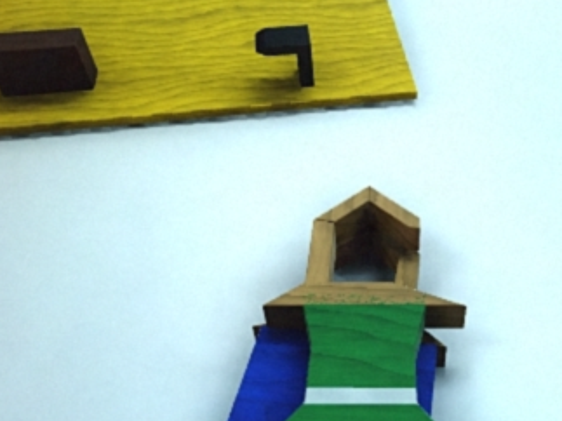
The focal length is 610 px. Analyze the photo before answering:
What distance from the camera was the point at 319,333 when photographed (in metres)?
0.107

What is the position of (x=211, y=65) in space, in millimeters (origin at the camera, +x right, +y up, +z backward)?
(-21, 46, -204)

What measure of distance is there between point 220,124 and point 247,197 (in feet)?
0.119

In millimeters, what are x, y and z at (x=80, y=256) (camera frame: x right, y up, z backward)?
(-45, -11, -151)

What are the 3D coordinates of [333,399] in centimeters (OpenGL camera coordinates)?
(0.8, -3.0, -9.6)

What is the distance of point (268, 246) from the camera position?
14.6 cm

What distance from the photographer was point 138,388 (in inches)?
4.76

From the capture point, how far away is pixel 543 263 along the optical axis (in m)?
0.131

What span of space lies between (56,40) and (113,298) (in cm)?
8.9

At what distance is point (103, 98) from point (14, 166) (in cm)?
3.2

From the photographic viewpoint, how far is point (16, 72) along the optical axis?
0.195 meters

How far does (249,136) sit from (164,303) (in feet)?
0.208

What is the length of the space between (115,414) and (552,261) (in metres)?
0.096

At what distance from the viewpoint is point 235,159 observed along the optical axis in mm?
174

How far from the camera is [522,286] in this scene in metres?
0.127

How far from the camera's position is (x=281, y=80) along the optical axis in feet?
0.639

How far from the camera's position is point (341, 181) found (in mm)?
162
